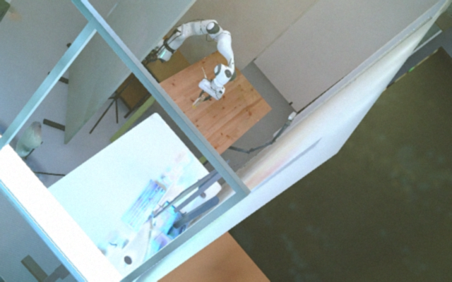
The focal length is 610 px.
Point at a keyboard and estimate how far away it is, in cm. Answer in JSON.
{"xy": [136, 211], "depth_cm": 387.8}
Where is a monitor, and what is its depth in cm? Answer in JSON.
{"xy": [162, 223], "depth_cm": 397.0}
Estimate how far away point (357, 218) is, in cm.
483.4
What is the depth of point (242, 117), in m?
5.28
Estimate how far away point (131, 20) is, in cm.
447.8
